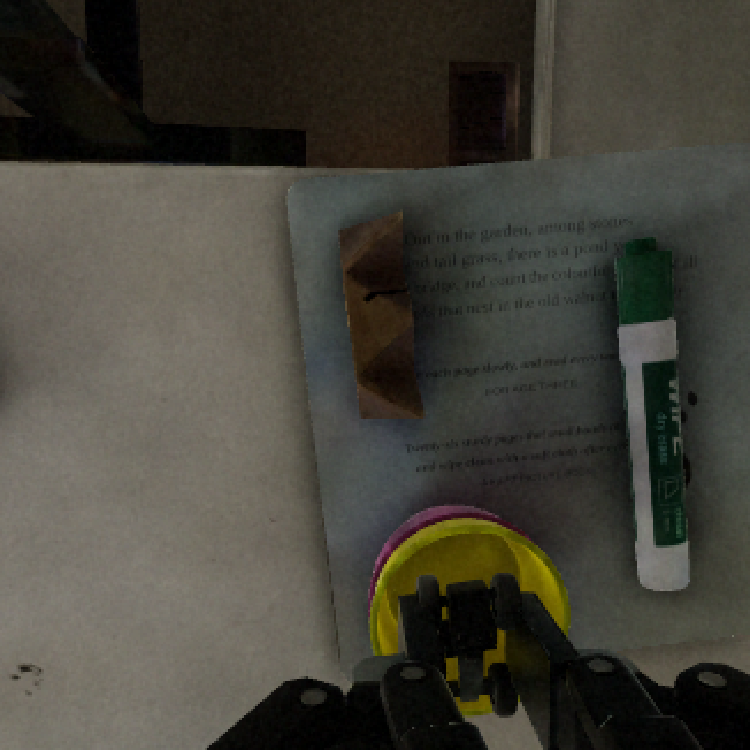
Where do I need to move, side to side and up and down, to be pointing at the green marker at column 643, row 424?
7.0 centimeters to the right / 4.5 centimeters up
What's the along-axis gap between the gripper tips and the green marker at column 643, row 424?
5.7 centimeters
